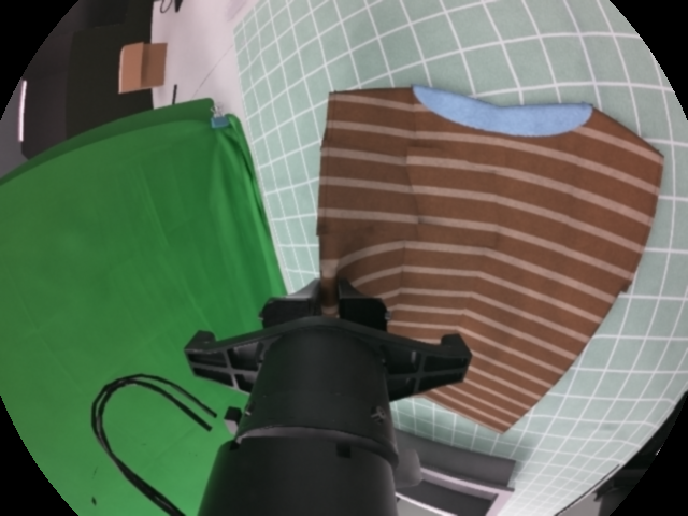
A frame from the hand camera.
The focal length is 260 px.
* **depth at the surface at (417, 156):** 20.5 cm
* **estimated depth of the surface at (318, 432):** 5.7 cm
* **real distance the surface at (205, 163) to the surface at (281, 142):** 16.1 cm
* **estimated depth of the surface at (326, 212):** 19.7 cm
* **camera range gap the surface at (205, 163) over the surface at (591, 195):** 25.9 cm
* **est. distance the surface at (326, 212) to the surface at (591, 195):** 22.5 cm
